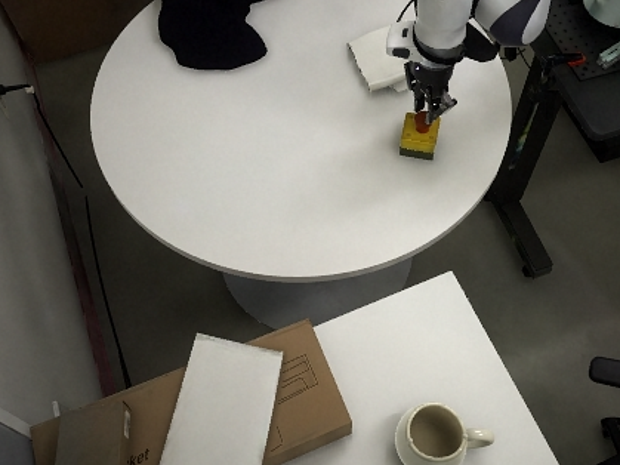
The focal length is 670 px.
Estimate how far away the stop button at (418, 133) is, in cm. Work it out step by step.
Actual size ≈ 6.9 cm
Edges: (402, 131), (436, 137)
Size in pixels = √((436 - 402)² + (137 - 131)²) = 35 px
Depth = focal length × actual size / size in pixels = 670 × 6.9 / 35 = 132.1 cm
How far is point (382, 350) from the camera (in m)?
1.17
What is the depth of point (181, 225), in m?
1.28
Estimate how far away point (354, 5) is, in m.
1.61
